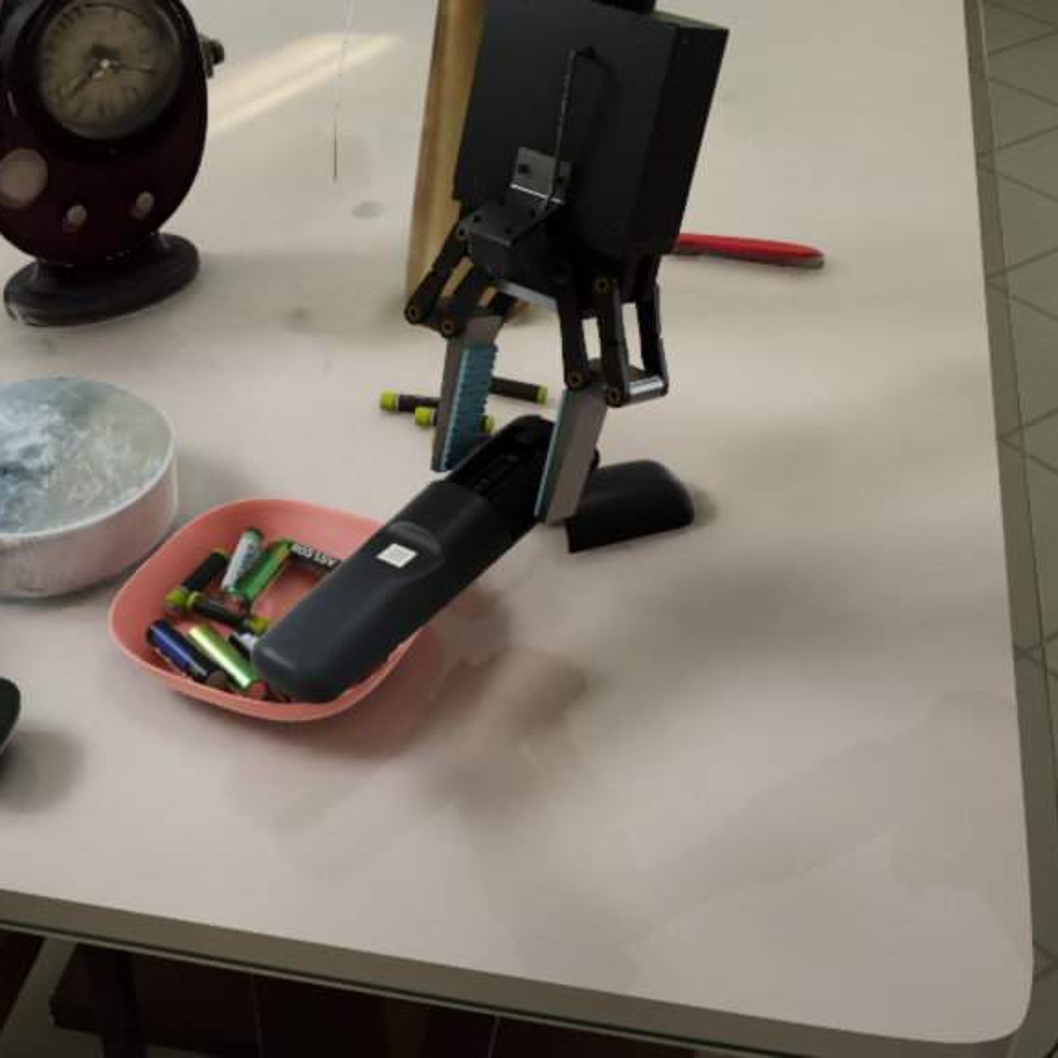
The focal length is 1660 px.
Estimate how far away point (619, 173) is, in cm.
66.4
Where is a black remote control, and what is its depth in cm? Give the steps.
Location: (483, 511)
Endpoints: (383, 524), (451, 600)
Apparent size = sqrt((451 - 383)**2 + (600 - 524)**2) = 102 px
Real size ~ 4.6 cm
Depth = focal length * real size / apparent size = 1660 * 4.6 / 102 = 74.9 cm
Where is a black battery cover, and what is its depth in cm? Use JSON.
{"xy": [638, 513], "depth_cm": 83.2}
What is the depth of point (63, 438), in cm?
84.5
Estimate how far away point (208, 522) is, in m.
0.817
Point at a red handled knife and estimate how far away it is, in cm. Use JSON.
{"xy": [814, 258], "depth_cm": 104.7}
